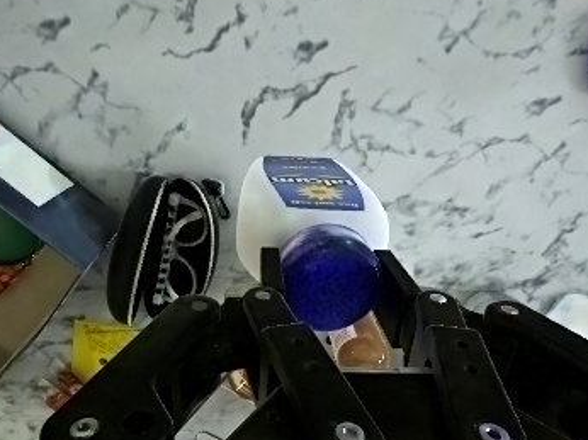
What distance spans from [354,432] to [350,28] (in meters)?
0.383

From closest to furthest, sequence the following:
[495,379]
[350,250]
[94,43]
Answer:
[495,379]
[350,250]
[94,43]

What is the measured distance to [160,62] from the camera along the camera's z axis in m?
0.389

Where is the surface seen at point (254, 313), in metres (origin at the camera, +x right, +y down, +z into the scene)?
(-0.011, 0.026, 0.111)

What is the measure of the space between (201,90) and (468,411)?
0.375m

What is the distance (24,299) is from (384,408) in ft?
1.609

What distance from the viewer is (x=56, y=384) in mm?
493

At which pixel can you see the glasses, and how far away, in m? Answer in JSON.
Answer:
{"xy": [174, 282], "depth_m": 0.442}

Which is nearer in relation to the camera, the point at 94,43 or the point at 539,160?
the point at 94,43

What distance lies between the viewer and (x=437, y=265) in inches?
18.90

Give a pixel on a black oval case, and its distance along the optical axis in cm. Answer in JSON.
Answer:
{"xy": [130, 243], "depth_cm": 35.4}

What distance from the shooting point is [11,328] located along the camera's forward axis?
0.459m

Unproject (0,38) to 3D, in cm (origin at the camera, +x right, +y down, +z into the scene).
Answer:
(-25.6, -15.5, 37.0)

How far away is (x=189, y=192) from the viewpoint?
422mm

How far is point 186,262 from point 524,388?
0.361 metres

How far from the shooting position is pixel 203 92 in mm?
400

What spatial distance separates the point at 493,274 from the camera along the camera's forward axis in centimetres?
49.0

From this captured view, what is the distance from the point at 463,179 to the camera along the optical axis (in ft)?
1.475
